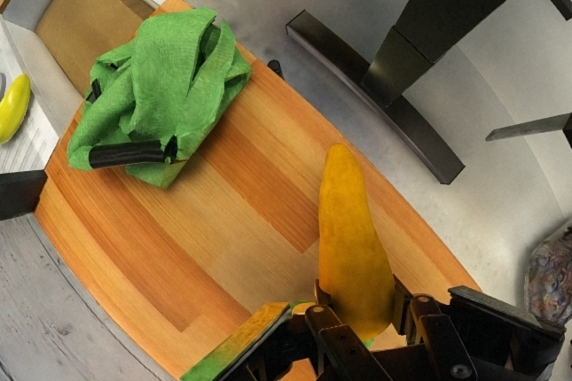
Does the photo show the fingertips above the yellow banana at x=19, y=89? no
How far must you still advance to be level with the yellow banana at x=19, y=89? 25 mm
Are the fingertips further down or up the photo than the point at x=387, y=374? up
